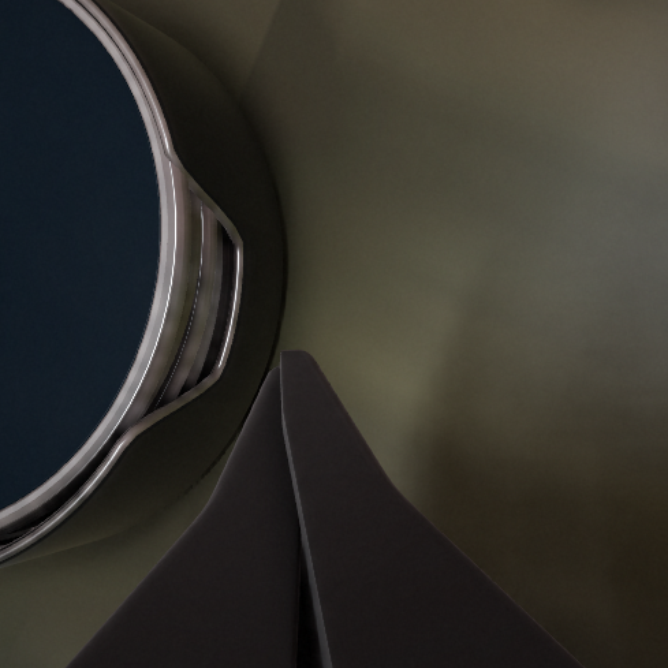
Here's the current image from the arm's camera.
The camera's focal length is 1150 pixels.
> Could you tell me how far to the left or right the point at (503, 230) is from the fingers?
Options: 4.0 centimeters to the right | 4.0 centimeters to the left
4.0 centimeters to the right
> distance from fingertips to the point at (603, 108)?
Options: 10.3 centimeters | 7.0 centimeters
10.3 centimeters
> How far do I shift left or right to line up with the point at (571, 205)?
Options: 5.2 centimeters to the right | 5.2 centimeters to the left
5.2 centimeters to the right
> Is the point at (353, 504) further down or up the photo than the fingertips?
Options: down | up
down
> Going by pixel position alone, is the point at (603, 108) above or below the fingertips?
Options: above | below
above
